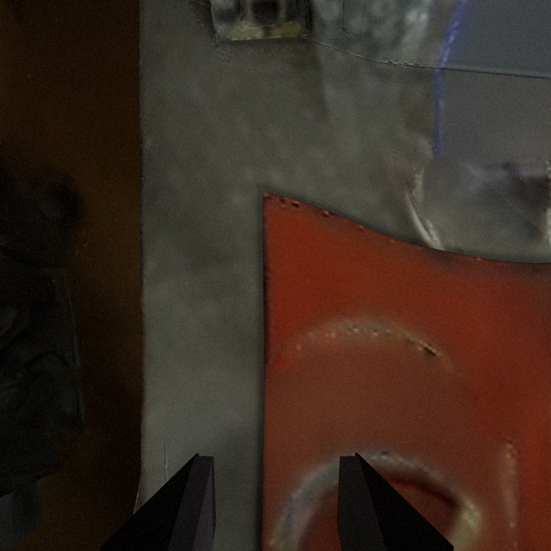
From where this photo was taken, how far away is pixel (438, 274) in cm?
17.7 cm or so.
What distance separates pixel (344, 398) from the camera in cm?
17.4 cm.
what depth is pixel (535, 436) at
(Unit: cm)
Estimated at 17.2 cm.
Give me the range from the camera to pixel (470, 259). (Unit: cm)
Roughly 17.8 cm.
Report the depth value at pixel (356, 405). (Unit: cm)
Roughly 17.4 cm from the viewpoint.
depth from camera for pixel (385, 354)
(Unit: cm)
Estimated at 17.5 cm.
